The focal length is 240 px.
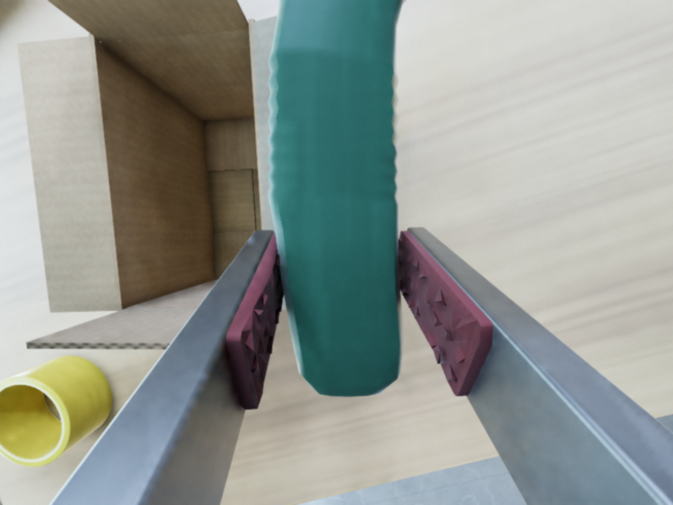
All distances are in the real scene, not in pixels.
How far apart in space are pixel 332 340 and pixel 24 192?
1.312 ft

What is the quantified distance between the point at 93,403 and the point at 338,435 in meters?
0.256

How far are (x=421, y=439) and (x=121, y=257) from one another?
30.8 centimetres

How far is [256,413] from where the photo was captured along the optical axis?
0.261 m

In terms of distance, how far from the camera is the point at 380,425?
252 mm

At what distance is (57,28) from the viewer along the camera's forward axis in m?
0.249

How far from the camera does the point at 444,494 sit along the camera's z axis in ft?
3.398

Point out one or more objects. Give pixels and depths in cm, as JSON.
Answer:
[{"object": "green utility knife", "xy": [350, 80], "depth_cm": 5.1}]

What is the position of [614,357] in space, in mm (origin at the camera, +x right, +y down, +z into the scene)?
(267, 102, 230)

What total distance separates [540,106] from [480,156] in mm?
67

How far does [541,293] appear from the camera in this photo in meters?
0.231

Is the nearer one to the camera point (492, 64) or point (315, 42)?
point (315, 42)

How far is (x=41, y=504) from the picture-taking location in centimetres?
28.9

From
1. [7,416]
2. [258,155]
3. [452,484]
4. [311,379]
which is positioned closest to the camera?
[311,379]

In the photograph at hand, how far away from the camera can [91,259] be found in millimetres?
148

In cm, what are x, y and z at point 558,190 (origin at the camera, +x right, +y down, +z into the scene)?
(20.7, -5.7, 22.4)

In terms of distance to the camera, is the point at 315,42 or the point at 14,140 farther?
the point at 14,140

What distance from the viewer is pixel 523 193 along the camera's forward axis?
22.6 cm
